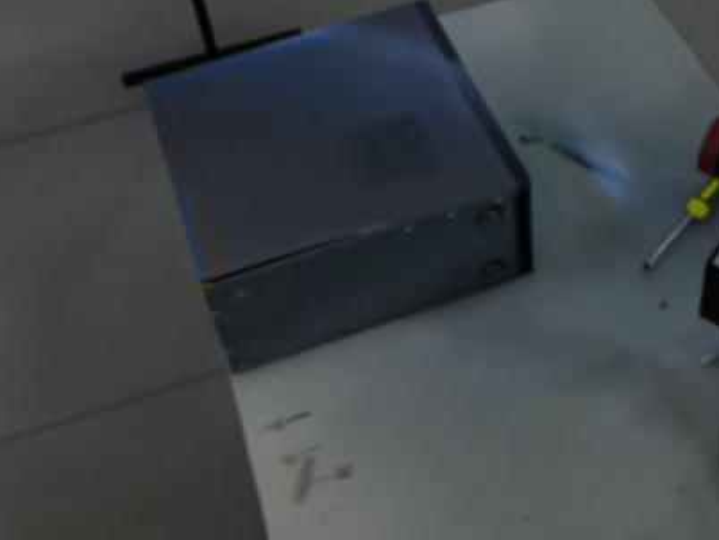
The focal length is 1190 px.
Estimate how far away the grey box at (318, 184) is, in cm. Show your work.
Real span ~ 36.8 cm
Edges: (186, 229), (498, 125)
Span in pixels = sqrt((498 - 186)**2 + (229 - 125)**2) = 329 px
Depth = focal length * real span / span in pixels = 1190 * 36.8 / 329 = 133.1 cm
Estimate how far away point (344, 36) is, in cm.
150.0
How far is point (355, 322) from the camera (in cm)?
136.1
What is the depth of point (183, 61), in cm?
284.9
